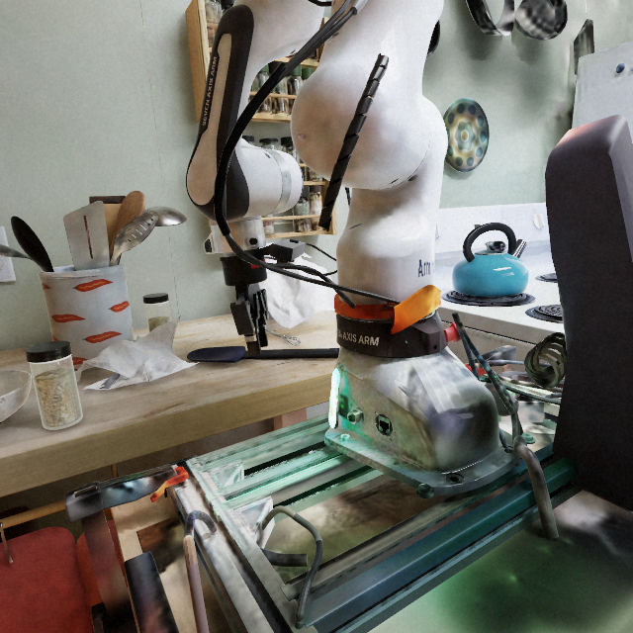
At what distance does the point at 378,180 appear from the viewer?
41.7cm

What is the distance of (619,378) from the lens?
40.3cm

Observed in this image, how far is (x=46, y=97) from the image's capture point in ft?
2.930

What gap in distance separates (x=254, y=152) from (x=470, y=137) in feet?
3.656

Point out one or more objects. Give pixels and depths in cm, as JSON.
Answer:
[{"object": "blue kettle", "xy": [491, 270], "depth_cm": 112.4}, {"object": "blue spatula", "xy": [215, 355], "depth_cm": 80.8}, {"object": "black spoon", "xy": [33, 246], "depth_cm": 72.5}, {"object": "crumpled white sheet", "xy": [117, 356], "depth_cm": 71.8}]

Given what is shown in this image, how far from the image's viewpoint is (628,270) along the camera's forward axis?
38.4 centimetres

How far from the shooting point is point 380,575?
32.4 cm

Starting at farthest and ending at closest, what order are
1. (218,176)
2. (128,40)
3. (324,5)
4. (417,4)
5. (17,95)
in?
(128,40) → (17,95) → (324,5) → (417,4) → (218,176)

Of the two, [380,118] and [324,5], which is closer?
[380,118]

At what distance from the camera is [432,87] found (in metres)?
1.379

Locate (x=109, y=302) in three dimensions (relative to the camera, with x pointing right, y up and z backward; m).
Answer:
(-0.371, 0.026, -0.782)

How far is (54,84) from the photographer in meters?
0.896

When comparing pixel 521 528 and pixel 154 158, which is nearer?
pixel 521 528

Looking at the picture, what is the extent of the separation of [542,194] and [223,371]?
1597mm

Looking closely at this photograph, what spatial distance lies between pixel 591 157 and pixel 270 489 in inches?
17.11

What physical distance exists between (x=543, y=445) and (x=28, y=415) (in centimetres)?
68.7

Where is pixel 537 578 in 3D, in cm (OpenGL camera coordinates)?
(18.0, -21.3, -35.6)

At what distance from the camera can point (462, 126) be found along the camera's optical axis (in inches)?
56.78
